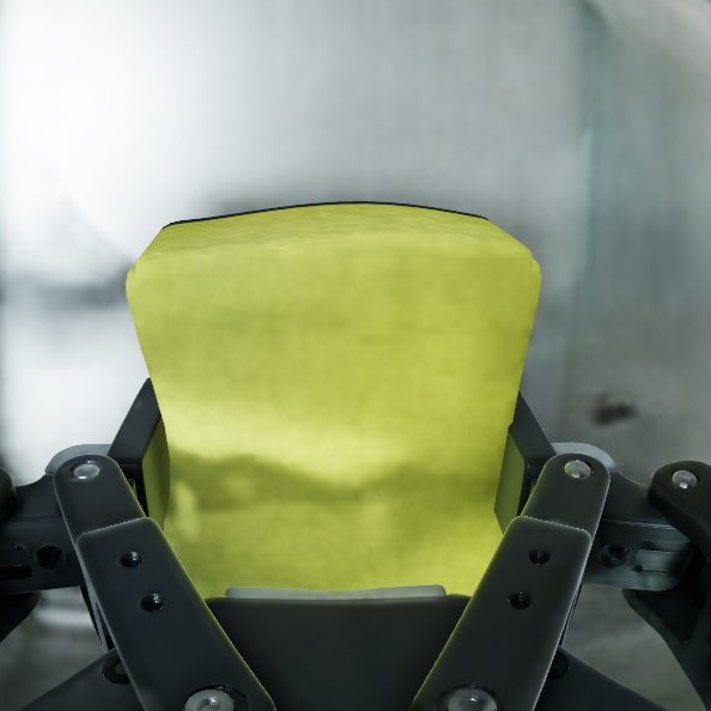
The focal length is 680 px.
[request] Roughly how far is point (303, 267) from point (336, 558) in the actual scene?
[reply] The distance is about 6.4 cm.
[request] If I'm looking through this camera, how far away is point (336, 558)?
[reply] 14.1 cm from the camera.
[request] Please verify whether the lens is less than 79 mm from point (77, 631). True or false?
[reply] false
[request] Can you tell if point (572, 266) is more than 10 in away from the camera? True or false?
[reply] false
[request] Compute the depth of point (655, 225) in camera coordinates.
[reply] Roughly 18.1 cm from the viewpoint.
